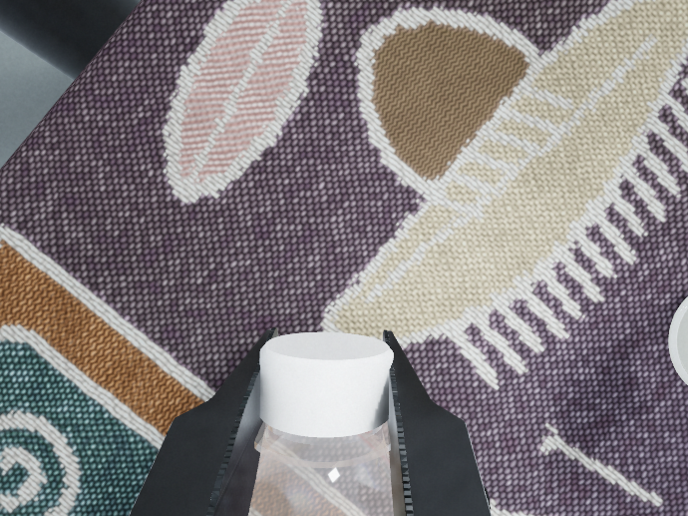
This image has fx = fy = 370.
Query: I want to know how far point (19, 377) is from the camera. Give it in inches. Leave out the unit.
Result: 6
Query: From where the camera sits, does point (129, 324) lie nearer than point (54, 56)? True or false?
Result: True.
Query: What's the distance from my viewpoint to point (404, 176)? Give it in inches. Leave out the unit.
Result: 7
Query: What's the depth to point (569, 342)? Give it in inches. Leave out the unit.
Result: 7
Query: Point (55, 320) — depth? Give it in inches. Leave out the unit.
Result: 7
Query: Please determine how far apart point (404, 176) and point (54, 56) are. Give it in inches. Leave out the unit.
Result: 17
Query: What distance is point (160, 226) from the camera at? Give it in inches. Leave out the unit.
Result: 7
